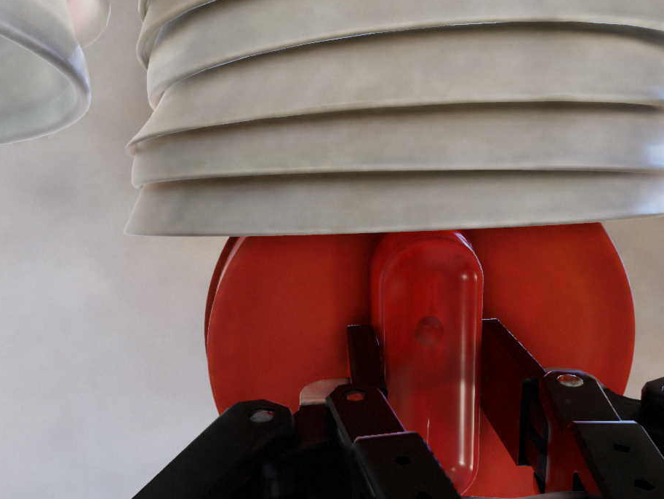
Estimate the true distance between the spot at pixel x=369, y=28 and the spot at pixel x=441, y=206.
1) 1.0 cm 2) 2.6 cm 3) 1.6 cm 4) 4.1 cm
4) 4.1 cm
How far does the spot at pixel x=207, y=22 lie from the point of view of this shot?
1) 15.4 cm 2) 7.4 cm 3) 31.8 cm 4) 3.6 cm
1) 15.4 cm
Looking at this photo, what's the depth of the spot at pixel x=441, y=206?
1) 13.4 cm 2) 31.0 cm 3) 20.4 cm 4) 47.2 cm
1) 13.4 cm
